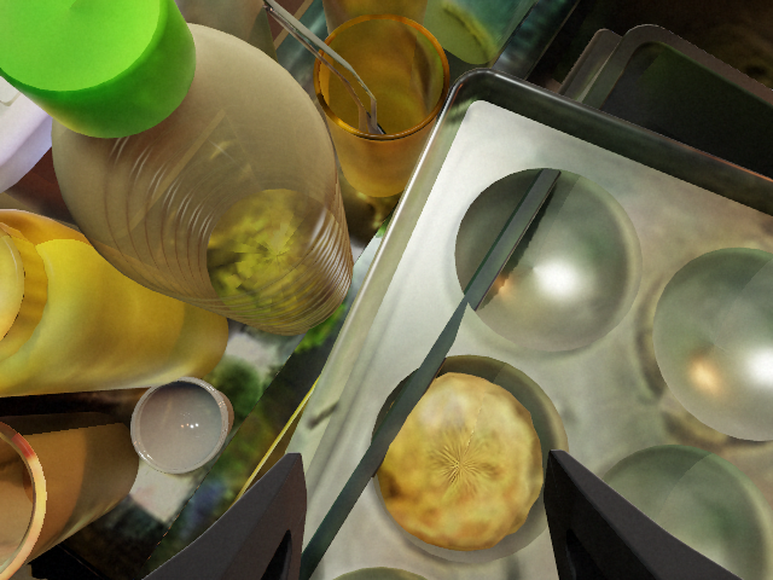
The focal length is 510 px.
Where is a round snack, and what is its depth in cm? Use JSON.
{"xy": [489, 451], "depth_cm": 16.1}
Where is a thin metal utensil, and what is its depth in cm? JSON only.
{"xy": [372, 117], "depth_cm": 27.7}
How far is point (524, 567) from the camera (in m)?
0.16
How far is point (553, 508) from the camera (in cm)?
10.1
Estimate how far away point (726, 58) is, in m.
0.25
